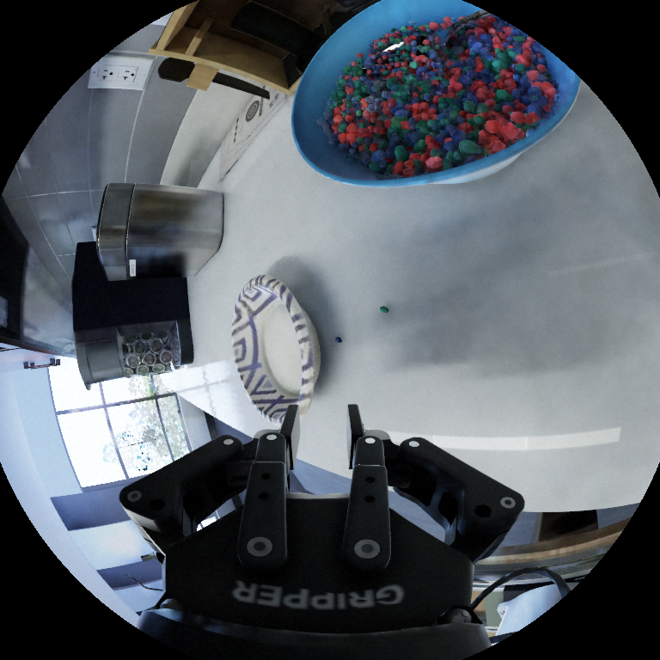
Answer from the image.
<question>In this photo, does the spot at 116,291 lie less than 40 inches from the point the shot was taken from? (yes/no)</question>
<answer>yes</answer>
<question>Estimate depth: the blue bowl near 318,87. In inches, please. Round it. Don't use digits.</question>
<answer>five inches</answer>
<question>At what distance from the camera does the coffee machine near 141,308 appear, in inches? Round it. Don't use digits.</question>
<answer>nineteen inches</answer>
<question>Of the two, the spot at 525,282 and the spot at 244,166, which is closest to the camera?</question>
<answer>the spot at 525,282</answer>
